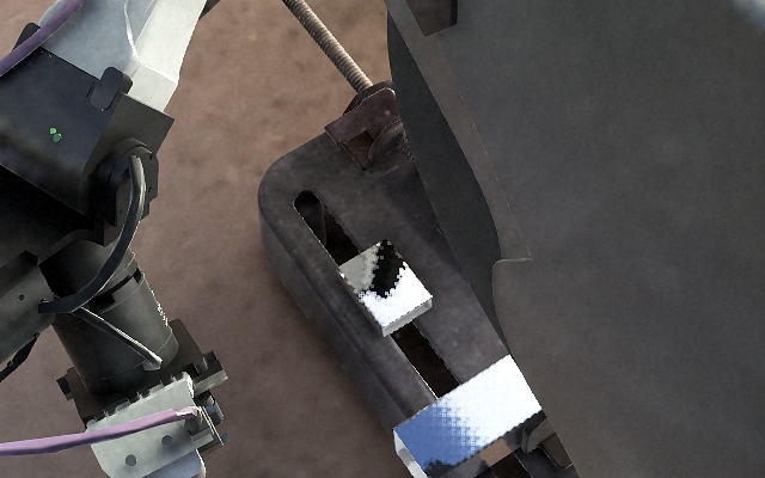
* **the small offcut real width (cm):** 4.0
* **lens-to-small offcut distance (cm):** 79.5
